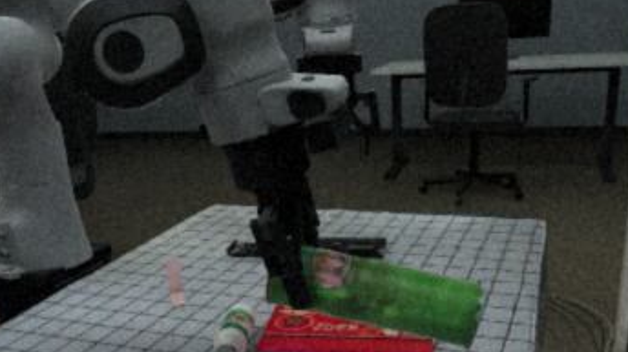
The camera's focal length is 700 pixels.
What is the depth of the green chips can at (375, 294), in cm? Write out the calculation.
True size ≈ 16.1 cm
Edges: (308, 281), (479, 316)
Size in pixels = √((479 - 308)² + (316 - 281)²) = 175 px
Distance = focal length · true size / size in pixels = 700 · 16.1 / 175 = 64.4 cm
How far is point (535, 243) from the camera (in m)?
1.151
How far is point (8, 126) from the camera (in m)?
1.041
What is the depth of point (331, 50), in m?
0.949
